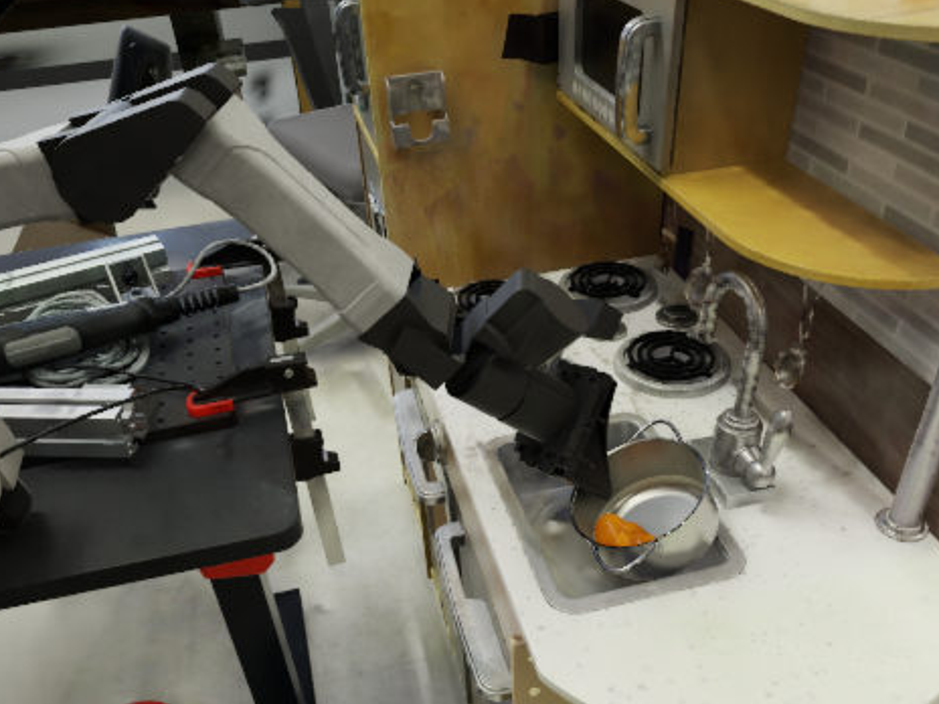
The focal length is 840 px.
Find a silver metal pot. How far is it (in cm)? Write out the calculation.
Position in the image: (658, 482)
Edges: (593, 550), (705, 467)
Size in pixels = sqrt((705 - 593)**2 + (550 - 467)**2) = 139 px
True size ~ 12.4 cm
Depth = focal length * true size / size in pixels = 840 * 12.4 / 139 = 74.9 cm
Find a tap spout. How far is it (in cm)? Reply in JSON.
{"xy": [755, 296], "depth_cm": 71.9}
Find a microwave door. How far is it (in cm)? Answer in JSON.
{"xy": [636, 29], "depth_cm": 73.1}
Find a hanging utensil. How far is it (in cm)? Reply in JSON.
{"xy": [786, 365], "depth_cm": 83.6}
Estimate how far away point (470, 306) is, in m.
1.096
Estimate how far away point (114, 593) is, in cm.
153.6
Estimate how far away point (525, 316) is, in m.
0.654
